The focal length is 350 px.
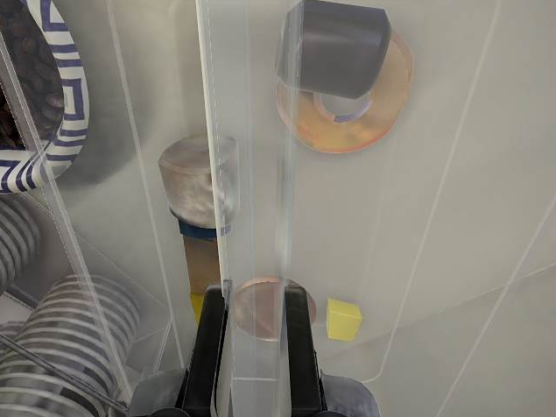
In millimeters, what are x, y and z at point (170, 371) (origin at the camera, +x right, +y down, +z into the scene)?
(-25, 37, 80)

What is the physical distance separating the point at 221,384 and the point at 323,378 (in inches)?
0.95

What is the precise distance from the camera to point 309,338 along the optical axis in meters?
0.086

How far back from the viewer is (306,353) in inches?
3.24

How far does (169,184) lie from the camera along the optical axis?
8.11 inches

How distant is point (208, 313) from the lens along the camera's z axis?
0.091 meters

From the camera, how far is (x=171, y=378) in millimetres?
78

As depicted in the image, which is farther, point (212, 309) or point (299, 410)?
point (212, 309)

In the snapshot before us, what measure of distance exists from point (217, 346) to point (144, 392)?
0.059 feet

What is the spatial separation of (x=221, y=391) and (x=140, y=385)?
1.8 centimetres

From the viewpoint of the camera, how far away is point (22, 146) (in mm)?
232

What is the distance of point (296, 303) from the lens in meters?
0.095

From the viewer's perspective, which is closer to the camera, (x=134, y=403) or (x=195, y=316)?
(x=134, y=403)

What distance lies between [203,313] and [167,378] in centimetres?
1.8

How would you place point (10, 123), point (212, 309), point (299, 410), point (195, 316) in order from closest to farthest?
point (299, 410), point (212, 309), point (10, 123), point (195, 316)

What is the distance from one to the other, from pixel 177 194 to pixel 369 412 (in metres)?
0.163

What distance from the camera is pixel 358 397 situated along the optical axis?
0.077 m

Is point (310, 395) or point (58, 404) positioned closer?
point (310, 395)

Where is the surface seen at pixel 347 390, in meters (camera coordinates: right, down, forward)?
(0.015, 0.040, 0.078)

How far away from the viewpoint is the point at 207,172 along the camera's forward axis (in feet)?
0.660

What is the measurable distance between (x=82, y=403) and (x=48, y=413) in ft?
0.082

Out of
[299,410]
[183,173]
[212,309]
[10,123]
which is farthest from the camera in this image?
[10,123]

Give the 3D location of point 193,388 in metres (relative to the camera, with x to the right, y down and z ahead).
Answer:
(-0.018, 0.038, 0.074)
